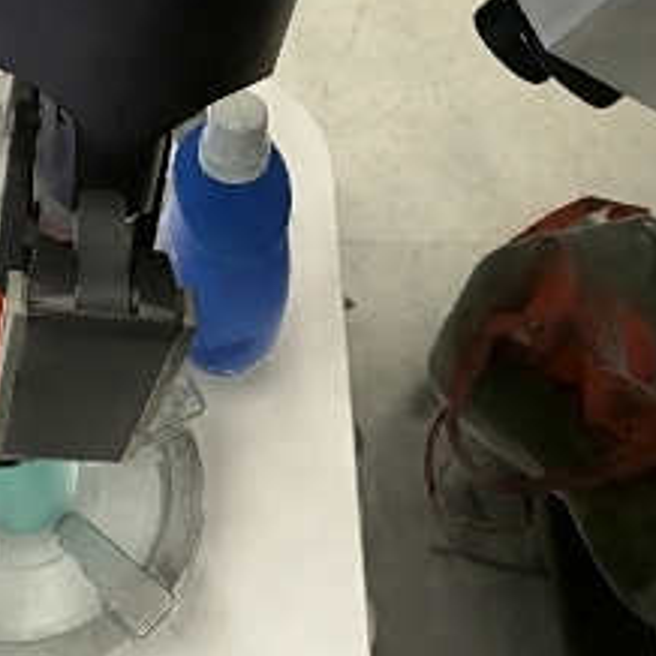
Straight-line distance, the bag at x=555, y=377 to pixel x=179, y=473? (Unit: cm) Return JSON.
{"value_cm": 39.3}
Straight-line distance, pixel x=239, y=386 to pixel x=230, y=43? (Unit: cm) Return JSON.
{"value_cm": 24.5}
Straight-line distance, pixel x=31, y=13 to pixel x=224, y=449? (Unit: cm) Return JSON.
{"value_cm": 24.8}
